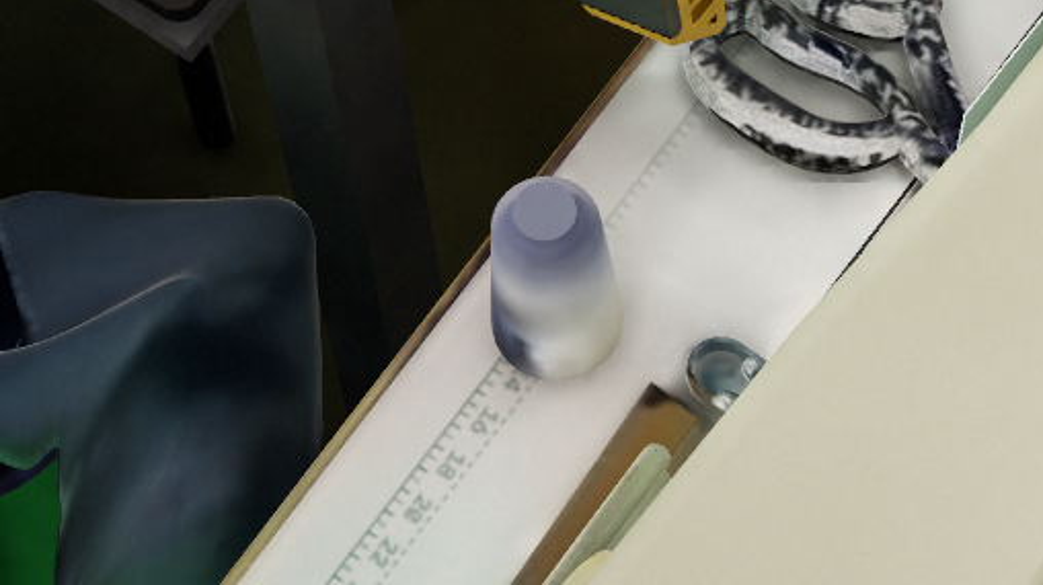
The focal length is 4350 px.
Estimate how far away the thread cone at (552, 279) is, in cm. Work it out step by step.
True size ~ 4.5 cm
Edges: (491, 279), (615, 279)
Size in the image = 615 - 491 = 124 px
Depth = focal length * true size / size in the image = 4350 * 4.5 / 124 = 157.9 cm
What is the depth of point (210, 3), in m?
1.610
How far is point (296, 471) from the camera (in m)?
1.622
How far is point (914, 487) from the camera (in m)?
1.273
